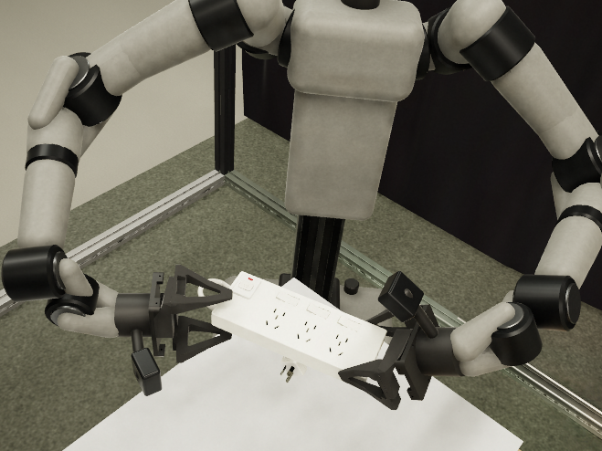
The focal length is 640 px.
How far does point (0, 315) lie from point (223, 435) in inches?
44.38

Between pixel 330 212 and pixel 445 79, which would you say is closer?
pixel 330 212

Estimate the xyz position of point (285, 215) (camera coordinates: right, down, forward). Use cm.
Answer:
(-5.3, -3.3, 217.2)

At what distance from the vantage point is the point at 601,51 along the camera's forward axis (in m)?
1.584

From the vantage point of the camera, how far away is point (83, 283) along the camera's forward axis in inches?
30.49

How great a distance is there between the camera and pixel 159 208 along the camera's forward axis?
2.147 m

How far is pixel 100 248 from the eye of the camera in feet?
6.560

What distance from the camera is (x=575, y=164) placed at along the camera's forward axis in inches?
35.03

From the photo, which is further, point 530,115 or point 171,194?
point 171,194

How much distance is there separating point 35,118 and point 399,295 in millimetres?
518

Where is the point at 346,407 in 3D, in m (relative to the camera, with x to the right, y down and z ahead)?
(0.073, 0.293, 1.020)

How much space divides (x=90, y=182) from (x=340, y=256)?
93.9cm

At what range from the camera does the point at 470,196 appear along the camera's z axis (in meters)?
2.068

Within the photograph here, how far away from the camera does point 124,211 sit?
2.185 meters

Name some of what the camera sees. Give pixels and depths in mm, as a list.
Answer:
- white power strip (283,319): 824 mm

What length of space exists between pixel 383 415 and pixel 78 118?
64.3 cm

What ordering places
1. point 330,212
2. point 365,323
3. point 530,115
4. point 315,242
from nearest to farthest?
point 365,323, point 530,115, point 330,212, point 315,242

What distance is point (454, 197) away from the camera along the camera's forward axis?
2.132 meters
